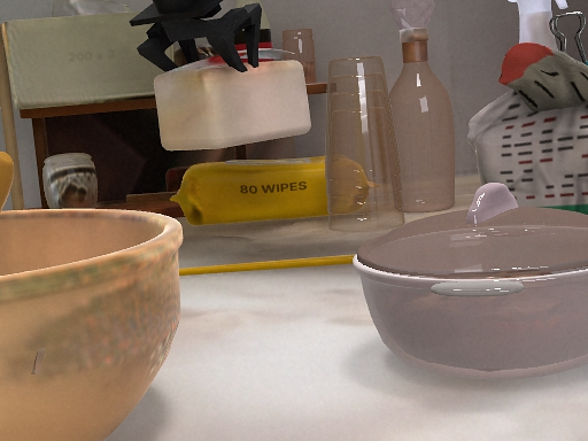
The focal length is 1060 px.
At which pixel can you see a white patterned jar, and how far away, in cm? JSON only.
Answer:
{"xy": [63, 187], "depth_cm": 128.3}

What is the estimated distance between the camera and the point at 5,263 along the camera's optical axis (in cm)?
64.1

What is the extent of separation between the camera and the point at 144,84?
124.2cm

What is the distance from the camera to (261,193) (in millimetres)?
1155

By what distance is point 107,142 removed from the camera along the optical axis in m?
1.371

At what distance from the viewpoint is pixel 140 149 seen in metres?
1.379

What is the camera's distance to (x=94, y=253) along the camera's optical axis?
0.622 metres

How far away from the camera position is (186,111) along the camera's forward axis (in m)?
1.024

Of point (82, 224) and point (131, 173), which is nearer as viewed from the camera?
point (82, 224)

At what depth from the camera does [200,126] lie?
1.014 meters

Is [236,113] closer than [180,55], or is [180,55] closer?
[236,113]

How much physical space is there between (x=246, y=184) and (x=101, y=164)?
29.9 cm

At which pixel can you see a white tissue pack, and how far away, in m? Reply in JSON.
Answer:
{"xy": [258, 94], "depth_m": 1.048}

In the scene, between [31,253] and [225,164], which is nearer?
[31,253]

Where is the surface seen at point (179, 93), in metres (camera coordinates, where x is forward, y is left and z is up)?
(1.026, 0.111, 0.123)

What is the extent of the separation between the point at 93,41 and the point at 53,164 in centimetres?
16.3

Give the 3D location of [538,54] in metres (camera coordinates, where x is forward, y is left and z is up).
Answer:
(0.723, -0.167, 0.113)

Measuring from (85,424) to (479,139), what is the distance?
16.39 inches

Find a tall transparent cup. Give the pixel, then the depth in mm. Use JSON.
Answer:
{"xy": [357, 102], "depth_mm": 1046}

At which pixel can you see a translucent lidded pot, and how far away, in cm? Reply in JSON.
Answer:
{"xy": [488, 248], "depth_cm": 53.4}

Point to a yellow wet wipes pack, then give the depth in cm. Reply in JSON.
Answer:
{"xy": [275, 187], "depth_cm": 115.3}

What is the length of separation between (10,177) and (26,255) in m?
0.155
